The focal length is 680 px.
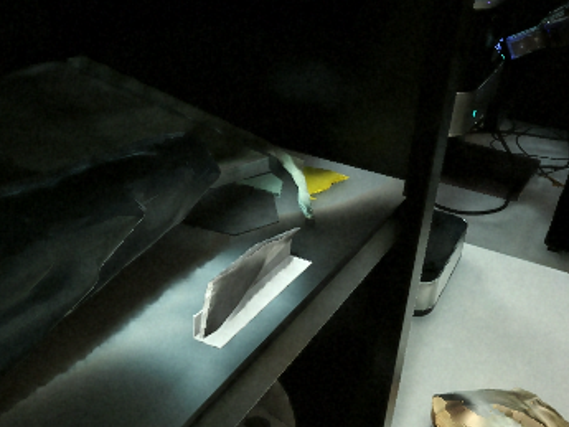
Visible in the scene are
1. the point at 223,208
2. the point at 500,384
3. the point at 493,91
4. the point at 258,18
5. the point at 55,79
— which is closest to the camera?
the point at 223,208

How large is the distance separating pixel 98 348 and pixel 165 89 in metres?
0.276

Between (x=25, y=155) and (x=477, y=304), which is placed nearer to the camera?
(x=25, y=155)

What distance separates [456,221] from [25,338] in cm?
78.1

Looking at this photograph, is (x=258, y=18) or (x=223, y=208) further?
(x=258, y=18)

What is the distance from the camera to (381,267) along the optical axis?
0.464m

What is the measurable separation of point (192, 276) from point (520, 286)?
0.676m

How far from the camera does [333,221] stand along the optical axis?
36.8cm

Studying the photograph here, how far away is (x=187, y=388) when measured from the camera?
24.1 centimetres

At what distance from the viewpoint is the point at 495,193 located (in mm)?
1441

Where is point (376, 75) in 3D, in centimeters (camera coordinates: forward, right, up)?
(41.3, 5.5, 8.3)

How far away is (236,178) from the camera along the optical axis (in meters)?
0.404

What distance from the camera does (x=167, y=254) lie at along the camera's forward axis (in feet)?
1.060

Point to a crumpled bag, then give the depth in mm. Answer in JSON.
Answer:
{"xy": [498, 422], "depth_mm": 579}

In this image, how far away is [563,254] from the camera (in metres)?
1.240

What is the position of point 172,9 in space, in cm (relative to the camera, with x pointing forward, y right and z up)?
(46.4, -7.6, 13.8)

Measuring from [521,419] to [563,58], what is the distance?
1.428 meters

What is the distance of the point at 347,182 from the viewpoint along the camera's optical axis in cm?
41.7
